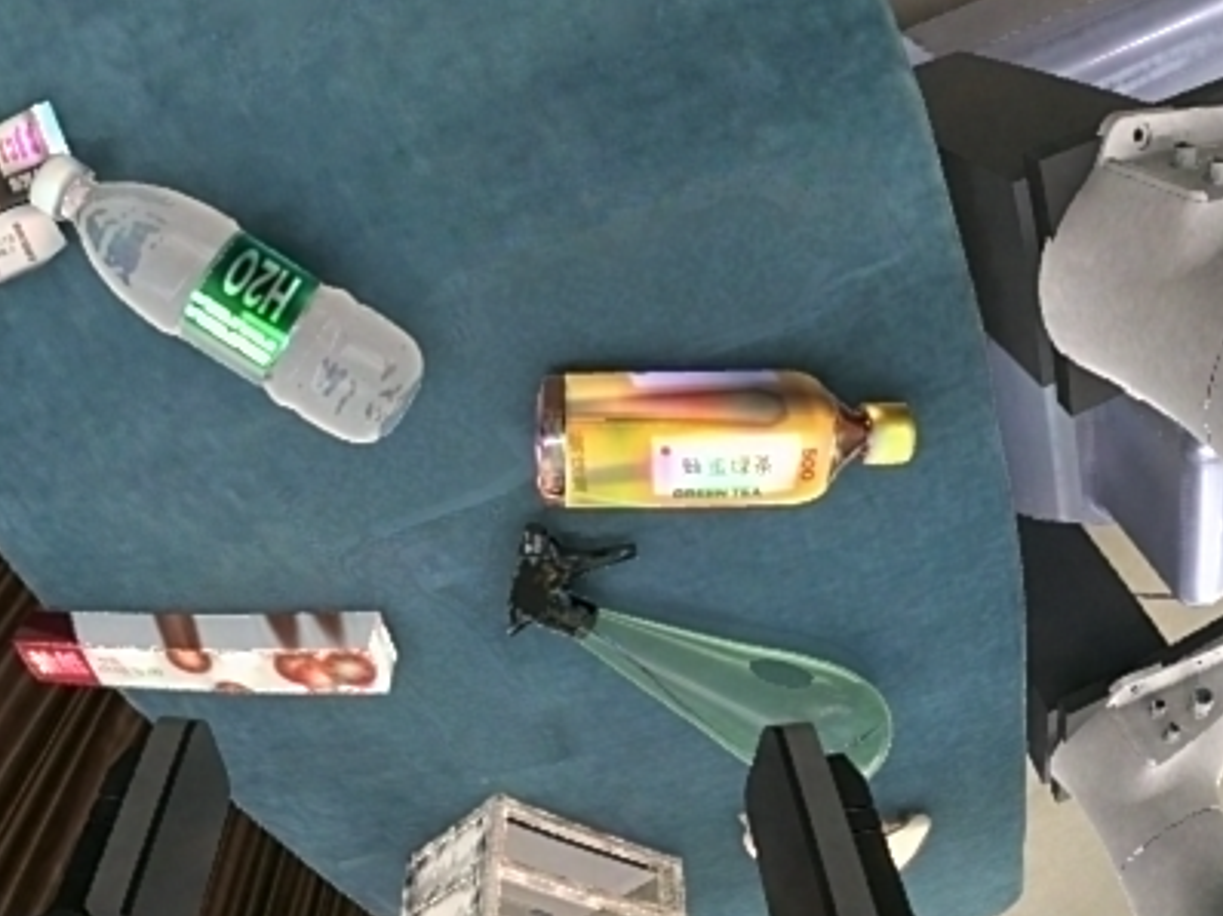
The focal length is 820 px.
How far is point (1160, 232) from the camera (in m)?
0.313
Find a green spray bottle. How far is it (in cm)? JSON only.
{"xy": [702, 671], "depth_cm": 48.6}
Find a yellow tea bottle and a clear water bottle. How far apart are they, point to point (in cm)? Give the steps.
Yellow tea bottle: at (689, 447), depth ≈ 40.0 cm
Clear water bottle: at (216, 275), depth ≈ 37.5 cm
Difference across the image ≈ 24.4 cm
Depth difference = 40.0 − 37.5 = 2.5 cm
Straight-line distance = √(difference across the image² + depth difference²) = √(24.4² + 2.5²) = 24.5 cm
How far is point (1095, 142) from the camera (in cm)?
35.9
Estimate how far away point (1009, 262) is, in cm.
43.8
